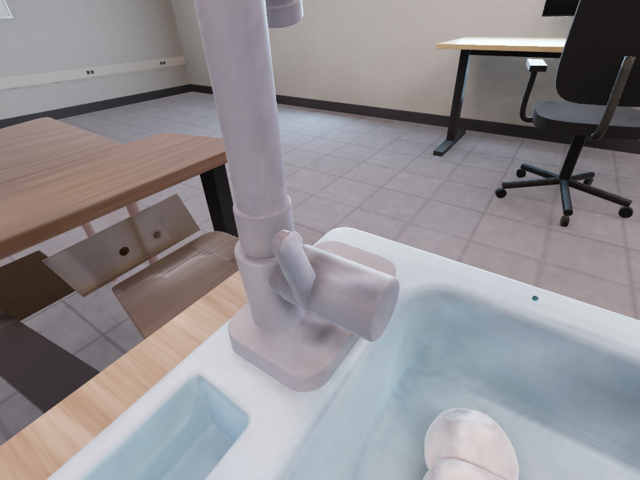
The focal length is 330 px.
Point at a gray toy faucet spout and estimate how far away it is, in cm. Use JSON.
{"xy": [247, 101], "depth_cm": 9.8}
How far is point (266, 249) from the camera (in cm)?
12.5
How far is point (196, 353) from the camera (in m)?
0.15
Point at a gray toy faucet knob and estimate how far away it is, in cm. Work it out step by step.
Location: (310, 289)
Opposite edges: (316, 314), (341, 257)
Size in pixels = √((341 - 316)² + (314 - 257)²) = 62 px
Actual size ≈ 2.3 cm
Depth = focal length · actual size / size in pixels = 330 · 2.3 / 62 = 12.2 cm
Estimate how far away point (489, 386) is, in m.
0.19
